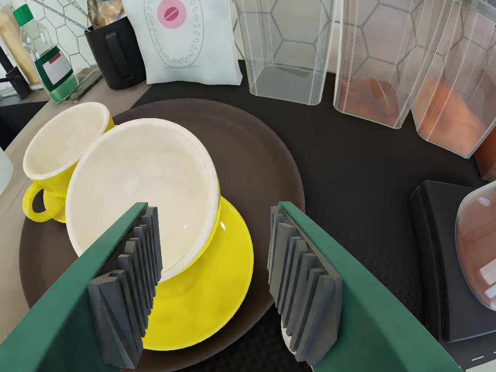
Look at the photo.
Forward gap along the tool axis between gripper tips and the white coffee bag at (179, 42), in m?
About 0.247 m
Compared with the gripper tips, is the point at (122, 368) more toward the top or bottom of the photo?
Bottom
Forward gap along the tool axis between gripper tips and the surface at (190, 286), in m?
About 0.064 m
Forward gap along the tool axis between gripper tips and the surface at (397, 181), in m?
About 0.111 m
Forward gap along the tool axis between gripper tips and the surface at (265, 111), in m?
About 0.208 m
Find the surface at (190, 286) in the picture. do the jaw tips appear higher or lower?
Higher
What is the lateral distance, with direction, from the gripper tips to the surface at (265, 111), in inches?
Right 2.5 in
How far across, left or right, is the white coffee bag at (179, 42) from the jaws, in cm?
Left 4.0 cm
